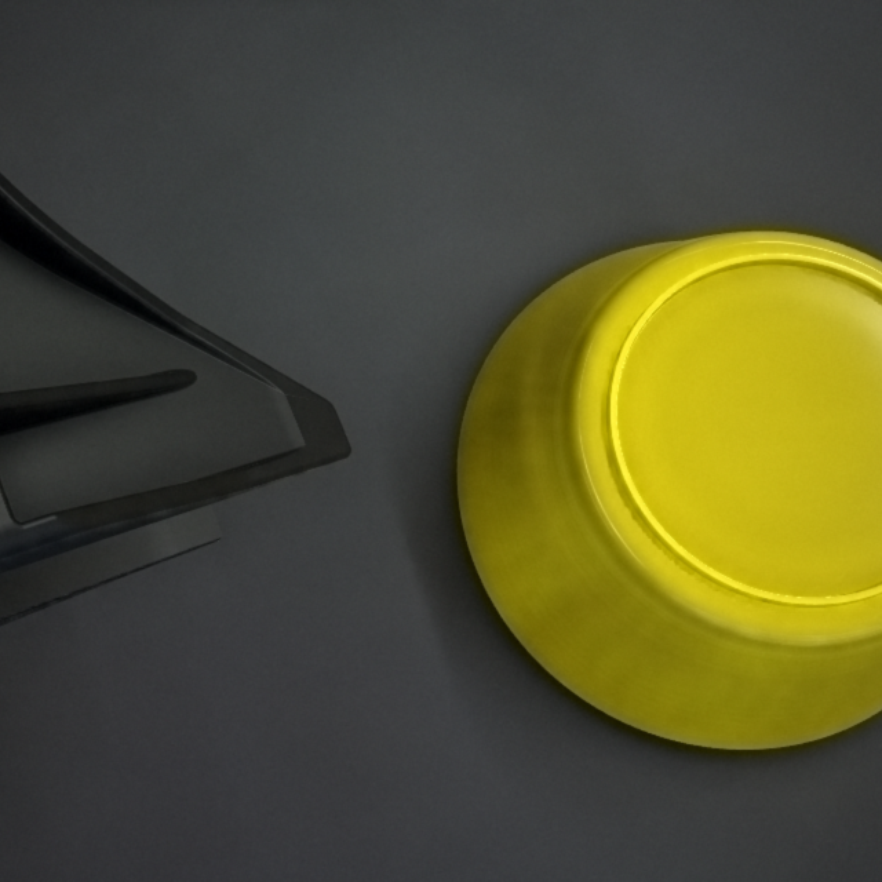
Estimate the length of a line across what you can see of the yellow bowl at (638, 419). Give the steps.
Physical size ≈ 15.8 cm
Edges: (731, 233), (731, 749)
Apparent size = 749 − 233 = 516 px
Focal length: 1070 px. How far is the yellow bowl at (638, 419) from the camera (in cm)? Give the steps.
Distance from the camera = focal length × physical size ÷ apparent size = 1070 × 15.8 ÷ 516 = 32.8 cm
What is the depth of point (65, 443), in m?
0.187
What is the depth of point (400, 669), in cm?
34.7
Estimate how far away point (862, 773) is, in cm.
35.1
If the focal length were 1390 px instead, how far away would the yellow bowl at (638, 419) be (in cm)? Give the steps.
Distance from the camera = focal length × physical size ÷ apparent size = 1390 × 15.8 ÷ 516 = 42.6 cm
